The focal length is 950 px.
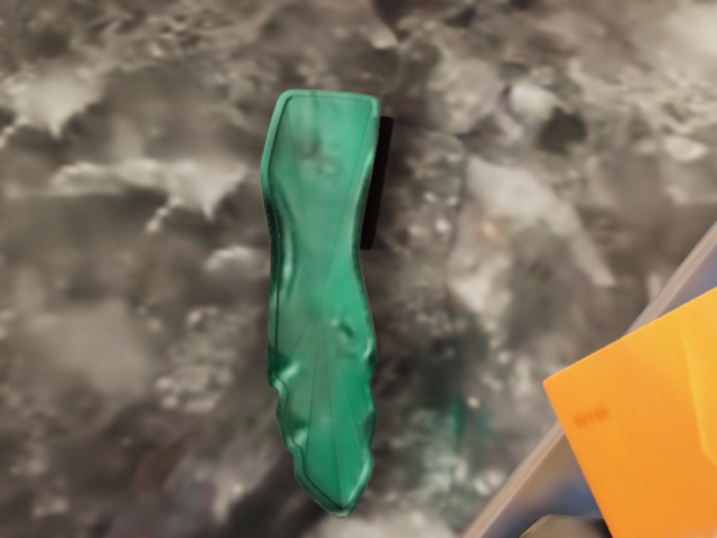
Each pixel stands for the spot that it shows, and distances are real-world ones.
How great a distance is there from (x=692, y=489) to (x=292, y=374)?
0.675 ft

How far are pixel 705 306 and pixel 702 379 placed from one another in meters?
0.016

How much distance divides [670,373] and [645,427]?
0.80 inches

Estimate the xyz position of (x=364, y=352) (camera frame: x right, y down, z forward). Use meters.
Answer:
(0.002, 0.032, 0.367)

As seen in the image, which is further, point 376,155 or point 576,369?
point 376,155

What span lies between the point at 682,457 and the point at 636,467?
2.1cm

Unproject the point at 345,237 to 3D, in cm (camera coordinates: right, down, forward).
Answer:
(-0.5, -1.3, 37.5)

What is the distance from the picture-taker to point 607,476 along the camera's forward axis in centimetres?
21.6

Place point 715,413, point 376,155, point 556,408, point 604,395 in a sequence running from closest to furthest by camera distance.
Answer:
point 715,413 → point 604,395 → point 556,408 → point 376,155

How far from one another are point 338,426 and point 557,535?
0.135 meters

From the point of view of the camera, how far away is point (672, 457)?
0.185m

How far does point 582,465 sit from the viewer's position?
0.747 ft

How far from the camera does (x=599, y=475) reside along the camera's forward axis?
0.722ft

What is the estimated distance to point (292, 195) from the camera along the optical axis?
1.240 ft

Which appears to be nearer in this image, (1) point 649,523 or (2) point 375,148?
(1) point 649,523

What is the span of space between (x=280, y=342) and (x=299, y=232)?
0.044 meters

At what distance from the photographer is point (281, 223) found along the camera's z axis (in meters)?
0.375

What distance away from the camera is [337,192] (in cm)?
37.9

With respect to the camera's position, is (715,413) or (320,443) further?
(320,443)

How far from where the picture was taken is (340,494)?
1.187ft

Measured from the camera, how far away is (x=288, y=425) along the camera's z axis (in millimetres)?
365

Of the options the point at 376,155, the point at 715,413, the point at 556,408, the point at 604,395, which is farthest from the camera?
the point at 376,155

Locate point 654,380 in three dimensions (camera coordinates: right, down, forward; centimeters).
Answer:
(5.7, 2.1, 18.2)
